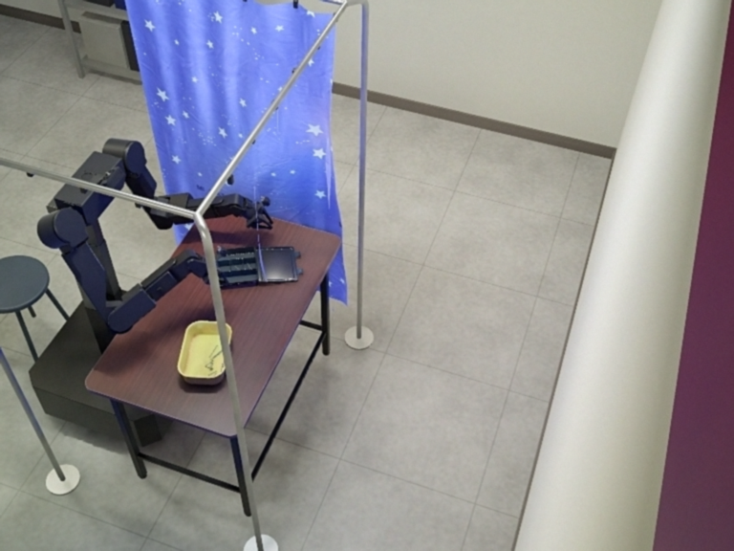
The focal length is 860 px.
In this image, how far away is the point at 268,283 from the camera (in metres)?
3.39

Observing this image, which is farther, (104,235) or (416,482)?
(104,235)

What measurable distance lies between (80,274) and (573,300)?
245.7cm

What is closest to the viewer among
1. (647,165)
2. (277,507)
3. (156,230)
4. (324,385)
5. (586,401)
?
(586,401)

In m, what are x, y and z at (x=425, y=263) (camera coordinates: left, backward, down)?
(-0.305, -4.474, -0.062)

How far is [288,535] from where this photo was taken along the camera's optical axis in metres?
3.48

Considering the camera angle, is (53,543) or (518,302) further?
(518,302)

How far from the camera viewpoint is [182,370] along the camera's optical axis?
3.07m

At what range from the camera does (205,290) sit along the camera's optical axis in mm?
3358

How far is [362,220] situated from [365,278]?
89.9 cm

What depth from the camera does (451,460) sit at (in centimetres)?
371.9

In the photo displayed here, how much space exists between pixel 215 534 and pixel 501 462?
123.6 centimetres

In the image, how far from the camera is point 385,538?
11.421ft

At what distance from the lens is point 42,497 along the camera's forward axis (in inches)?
140.47

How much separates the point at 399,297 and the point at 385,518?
118.9 cm

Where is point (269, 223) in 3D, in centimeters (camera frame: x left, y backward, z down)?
(39.0, -346.9, -20.9)

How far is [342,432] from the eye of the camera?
12.464 feet

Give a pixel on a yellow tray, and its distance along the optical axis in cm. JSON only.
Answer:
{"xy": [202, 349], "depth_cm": 316.6}
